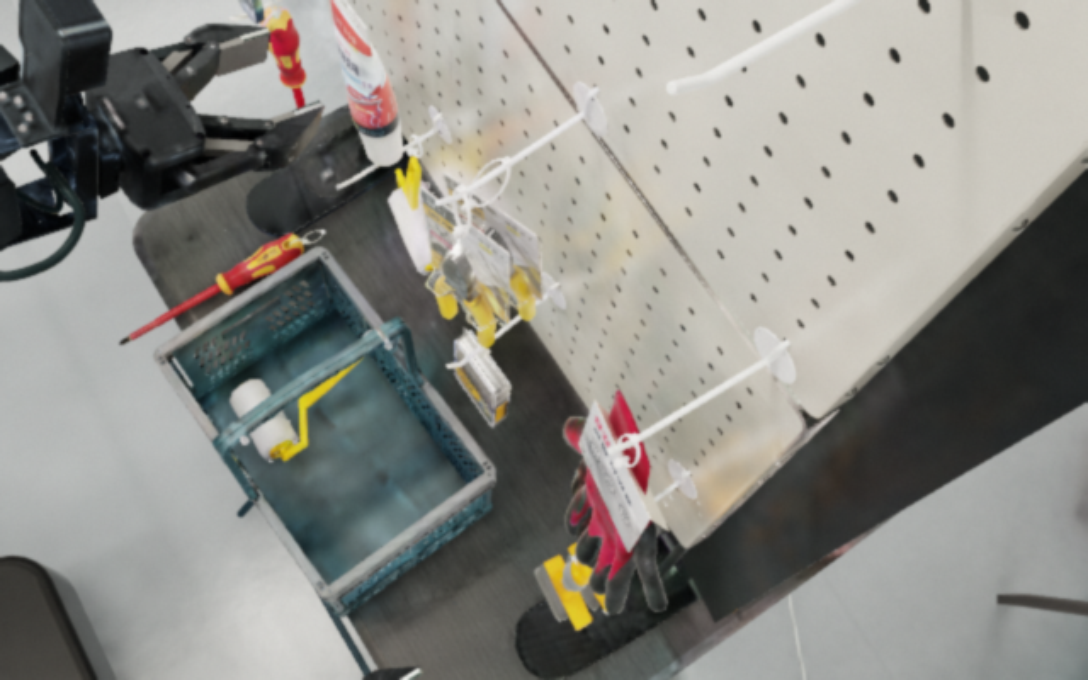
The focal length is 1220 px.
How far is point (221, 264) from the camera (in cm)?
137.5
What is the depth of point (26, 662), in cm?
170.1
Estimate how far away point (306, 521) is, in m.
1.28
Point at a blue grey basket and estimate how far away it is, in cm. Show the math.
Position in the image: (386, 470)
Edge pixels: (245, 290), (426, 557)
Size in the image = √((426 − 245)² + (557 − 290)²) = 323 px
Physical size ≈ 32.8 cm
Distance = focal length × physical size / size in the image = 1220 × 32.8 / 323 = 123.9 cm
